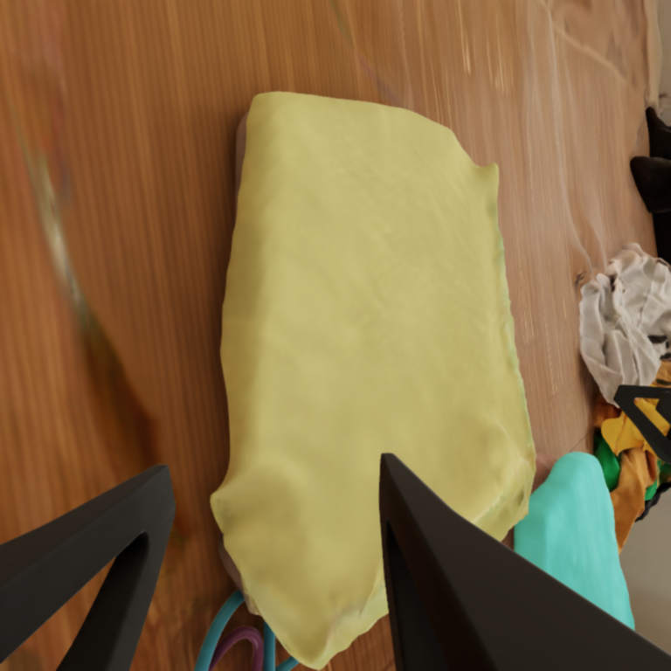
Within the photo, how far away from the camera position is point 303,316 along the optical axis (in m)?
0.22

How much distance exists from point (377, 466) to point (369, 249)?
120 mm

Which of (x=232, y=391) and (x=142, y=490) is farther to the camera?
(x=232, y=391)

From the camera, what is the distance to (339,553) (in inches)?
8.23

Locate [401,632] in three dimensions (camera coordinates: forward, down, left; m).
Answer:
(0.078, 0.053, -0.012)

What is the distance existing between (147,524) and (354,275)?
0.17 m

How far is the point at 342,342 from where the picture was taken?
0.23m

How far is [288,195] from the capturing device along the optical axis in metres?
0.22

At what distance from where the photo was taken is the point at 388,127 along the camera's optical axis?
0.28 m

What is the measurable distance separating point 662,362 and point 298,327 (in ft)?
2.79

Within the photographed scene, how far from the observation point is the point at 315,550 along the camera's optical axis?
20.3 cm

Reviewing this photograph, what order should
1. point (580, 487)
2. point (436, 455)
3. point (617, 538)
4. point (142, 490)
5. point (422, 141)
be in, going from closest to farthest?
1. point (142, 490)
2. point (436, 455)
3. point (422, 141)
4. point (580, 487)
5. point (617, 538)

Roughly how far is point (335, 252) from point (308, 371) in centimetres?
6.8

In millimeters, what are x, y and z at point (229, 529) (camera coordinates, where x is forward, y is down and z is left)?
(211, 92, 50)

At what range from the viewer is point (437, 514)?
2.64 inches

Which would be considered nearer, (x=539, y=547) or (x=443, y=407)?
(x=443, y=407)

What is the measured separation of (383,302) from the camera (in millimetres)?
254
